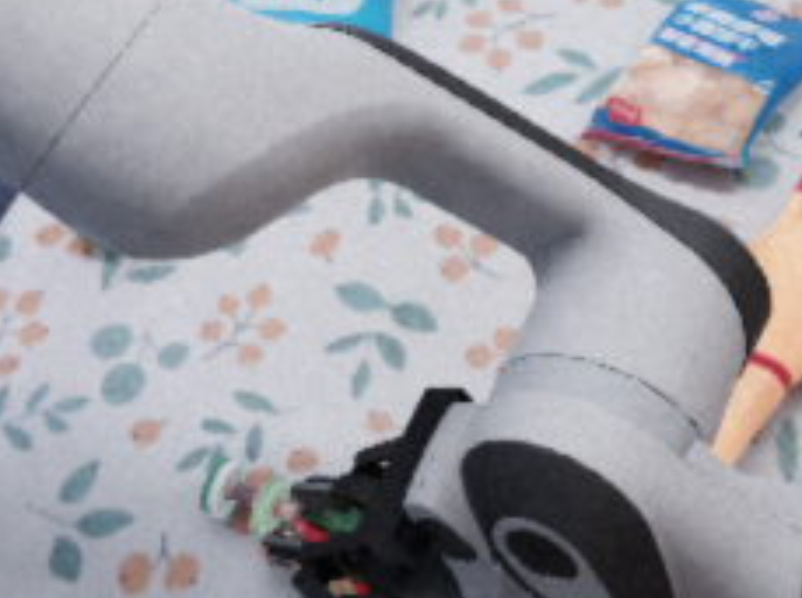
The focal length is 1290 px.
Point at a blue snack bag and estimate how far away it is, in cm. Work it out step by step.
Pixel: (660, 106)
Edge pixels: (651, 38), (764, 125)
Size in the image = sqrt((764 - 651)**2 + (125 - 38)**2) = 143 px
Actual size ~ 10.6 cm
Distance from the camera = focal length * actual size / size in the image = 1290 * 10.6 / 143 = 95.6 cm
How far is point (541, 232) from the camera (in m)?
0.581
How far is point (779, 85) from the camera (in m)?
0.933
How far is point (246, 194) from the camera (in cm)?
49.0
